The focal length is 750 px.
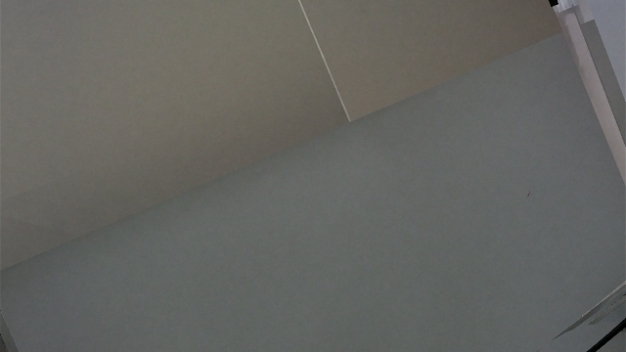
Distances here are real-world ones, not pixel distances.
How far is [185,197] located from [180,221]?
1.42 inches

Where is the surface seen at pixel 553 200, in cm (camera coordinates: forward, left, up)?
(147.6, -47.0, -4.9)

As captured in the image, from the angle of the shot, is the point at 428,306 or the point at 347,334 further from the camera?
the point at 428,306

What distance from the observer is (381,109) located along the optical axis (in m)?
1.30

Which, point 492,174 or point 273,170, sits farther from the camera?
point 492,174

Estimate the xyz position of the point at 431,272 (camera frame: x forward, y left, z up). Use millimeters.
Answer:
(1292, -203, -165)

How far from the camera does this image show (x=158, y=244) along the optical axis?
1.05 m

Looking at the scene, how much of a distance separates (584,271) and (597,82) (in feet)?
1.30

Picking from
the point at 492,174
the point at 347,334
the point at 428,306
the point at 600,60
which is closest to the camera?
the point at 347,334

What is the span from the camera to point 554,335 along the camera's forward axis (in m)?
1.40

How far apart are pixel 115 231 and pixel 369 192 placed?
43.1 cm

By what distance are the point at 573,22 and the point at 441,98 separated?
397 millimetres

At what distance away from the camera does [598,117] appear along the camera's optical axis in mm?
1596

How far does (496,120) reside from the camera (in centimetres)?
143.8

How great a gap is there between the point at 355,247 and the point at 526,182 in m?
0.42

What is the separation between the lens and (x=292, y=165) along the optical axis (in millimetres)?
1184

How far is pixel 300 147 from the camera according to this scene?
119.7 cm

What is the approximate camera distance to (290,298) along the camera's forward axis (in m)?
1.14

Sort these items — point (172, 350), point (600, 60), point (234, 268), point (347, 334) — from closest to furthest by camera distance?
1. point (172, 350)
2. point (234, 268)
3. point (347, 334)
4. point (600, 60)

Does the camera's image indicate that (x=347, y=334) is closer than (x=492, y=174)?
Yes

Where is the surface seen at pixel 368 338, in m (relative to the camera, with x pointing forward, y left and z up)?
(1.204, -0.088, -0.260)

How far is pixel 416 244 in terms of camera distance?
128.5 cm

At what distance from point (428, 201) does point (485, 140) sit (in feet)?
0.63
